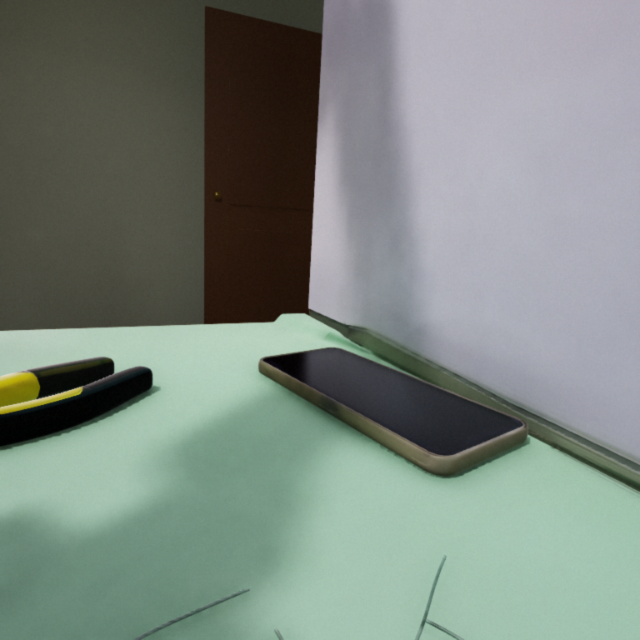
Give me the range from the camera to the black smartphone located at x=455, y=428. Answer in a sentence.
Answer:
The range from the camera to the black smartphone located at x=455, y=428 is 22.3 cm.
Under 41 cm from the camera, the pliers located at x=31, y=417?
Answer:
Yes.
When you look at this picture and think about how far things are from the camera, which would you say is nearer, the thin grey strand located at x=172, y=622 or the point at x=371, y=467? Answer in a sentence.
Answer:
Of the thin grey strand located at x=172, y=622 and the point at x=371, y=467, the camera is closer to the thin grey strand located at x=172, y=622.
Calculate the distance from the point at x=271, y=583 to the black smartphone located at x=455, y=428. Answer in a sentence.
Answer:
The point at x=271, y=583 and the black smartphone located at x=455, y=428 sit about 12.5 cm from each other.
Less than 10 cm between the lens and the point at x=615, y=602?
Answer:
No.
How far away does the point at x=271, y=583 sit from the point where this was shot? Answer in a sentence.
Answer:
By my estimate, the point at x=271, y=583 is 13.2 cm from the camera.
